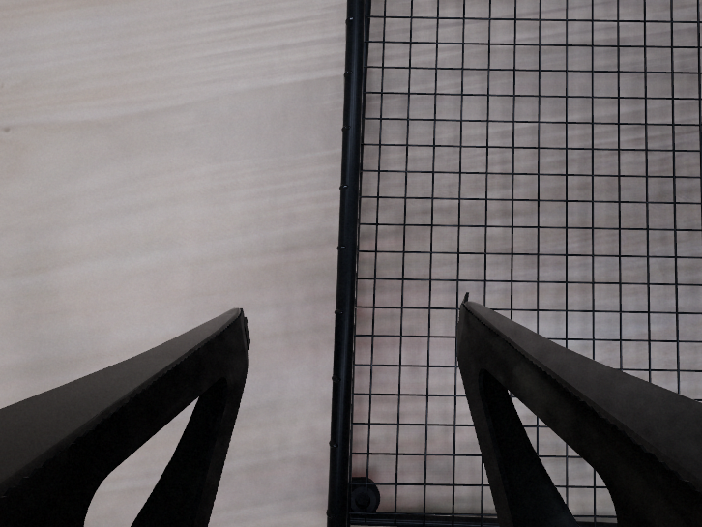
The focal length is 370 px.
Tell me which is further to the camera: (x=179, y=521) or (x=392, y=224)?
(x=392, y=224)

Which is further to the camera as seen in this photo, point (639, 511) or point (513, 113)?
point (513, 113)

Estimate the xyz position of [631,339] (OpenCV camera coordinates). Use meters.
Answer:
(0.129, 0.035, 0.167)

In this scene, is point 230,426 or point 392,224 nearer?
point 230,426

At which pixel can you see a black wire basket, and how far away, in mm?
(343,512), 72 mm

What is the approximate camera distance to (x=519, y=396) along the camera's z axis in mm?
63

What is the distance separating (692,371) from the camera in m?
0.165

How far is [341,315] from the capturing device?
0.074m

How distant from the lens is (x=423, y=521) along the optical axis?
0.164 m

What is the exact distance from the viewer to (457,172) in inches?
6.81

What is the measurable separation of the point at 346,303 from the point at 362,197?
0.349 feet

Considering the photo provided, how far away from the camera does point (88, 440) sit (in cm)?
4.2

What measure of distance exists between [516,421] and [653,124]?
17.4 centimetres

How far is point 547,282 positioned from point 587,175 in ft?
0.179

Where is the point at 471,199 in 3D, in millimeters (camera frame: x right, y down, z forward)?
(57, -30, 172)

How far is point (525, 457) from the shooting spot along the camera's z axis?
0.248ft

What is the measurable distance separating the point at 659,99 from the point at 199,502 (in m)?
0.239

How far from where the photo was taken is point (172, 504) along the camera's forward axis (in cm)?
7.2
